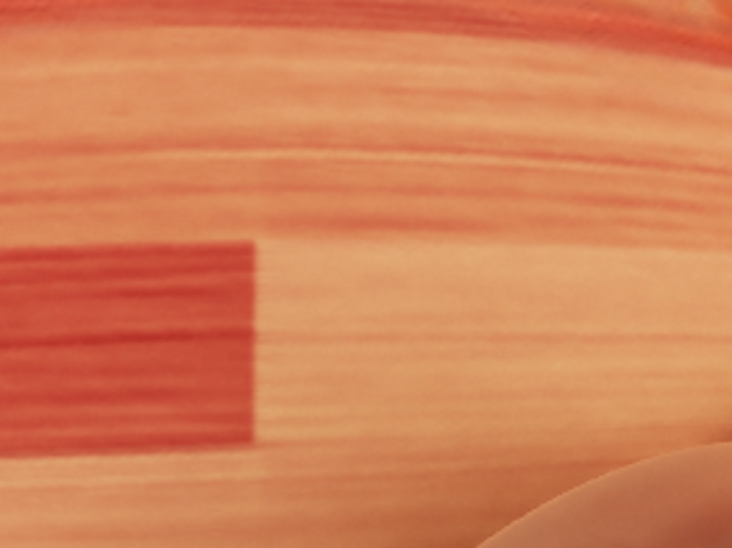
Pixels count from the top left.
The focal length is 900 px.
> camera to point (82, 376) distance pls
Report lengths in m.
0.119
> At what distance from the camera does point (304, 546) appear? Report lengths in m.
0.132
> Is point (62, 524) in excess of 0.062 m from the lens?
Yep
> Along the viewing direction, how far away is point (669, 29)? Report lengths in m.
0.130
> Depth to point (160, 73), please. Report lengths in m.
0.114
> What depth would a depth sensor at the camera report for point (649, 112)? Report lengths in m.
0.132
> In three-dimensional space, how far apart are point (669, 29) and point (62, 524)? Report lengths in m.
0.118
